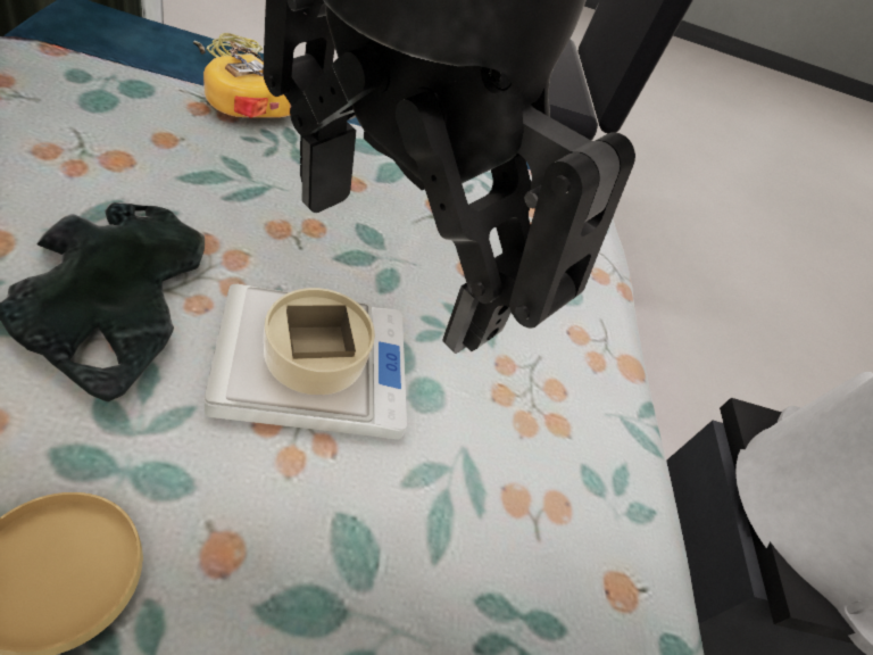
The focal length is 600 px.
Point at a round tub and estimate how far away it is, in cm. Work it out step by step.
Position in the image: (319, 325)
Endpoints: (263, 341), (373, 341)
Size in the image = 373 - 263 = 110 px
Actual size ≈ 6.7 cm
Depth = focal length * actual size / size in the image = 600 * 6.7 / 110 = 36.5 cm
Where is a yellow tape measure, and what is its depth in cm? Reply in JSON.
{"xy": [227, 76], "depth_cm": 54.6}
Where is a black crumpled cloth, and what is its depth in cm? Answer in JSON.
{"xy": [105, 260], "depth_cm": 40.2}
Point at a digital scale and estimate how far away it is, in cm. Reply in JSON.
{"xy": [349, 409], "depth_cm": 37.7}
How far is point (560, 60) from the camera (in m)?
1.456
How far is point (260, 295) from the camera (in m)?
0.417
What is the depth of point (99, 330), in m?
0.376
